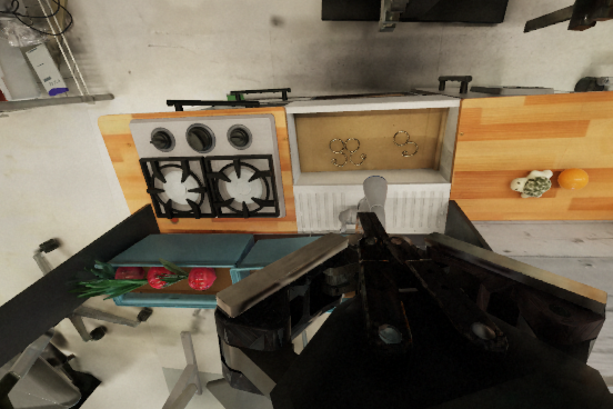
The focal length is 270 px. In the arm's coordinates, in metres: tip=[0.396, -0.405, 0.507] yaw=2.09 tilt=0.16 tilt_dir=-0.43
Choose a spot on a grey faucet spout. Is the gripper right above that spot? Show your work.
Grey faucet spout: at (375, 197)
Where the gripper would land: (355, 120)
Offset right in the picture ≈ 0.031 m
Offset up in the picture ≈ -0.071 m
Picture right, in the arm's axes = (cos(yaw), sin(yaw)) = (cos(2.09), sin(2.09)) = (-0.496, 0.868)
Picture up, in the arm's axes = (-sin(yaw), cos(yaw)) = (-0.868, -0.496)
Move = offset right × picture right + offset up × picture up = 0.031 × (-0.496, 0.868) + (-0.071) × (-0.868, -0.496) = (0.046, 0.062) m
Goal = tip + move = (0.396, -0.405) + (0.046, 0.062) = (0.442, -0.343) m
Length of the move = √(0.046² + 0.062²) = 0.077 m
Lined up (within 0.02 m)? 0.077 ≥ 0.02, so no
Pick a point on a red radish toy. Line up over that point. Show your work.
Red radish toy: at (203, 282)
Where the gripper would land: (355, 120)
Offset right in the picture ≈ -0.244 m
Offset up in the picture ≈ -0.242 m
Picture right, in the arm's axes = (cos(yaw), sin(yaw)) = (cos(2.09), sin(2.09)) = (-0.496, 0.868)
Picture up, in the arm's axes = (-sin(yaw), cos(yaw)) = (-0.868, -0.496)
Move = offset right × picture right + offset up × picture up = -0.244 × (-0.496, 0.868) + (-0.242) × (-0.868, -0.496) = (0.331, -0.092) m
Goal = tip + move = (0.396, -0.405) + (0.331, -0.092) = (0.727, -0.497) m
Length of the move = √(0.331² + (-0.092)²) = 0.344 m
Lined up before moving (within 0.02 m)? 0.344 ≥ 0.02, so no
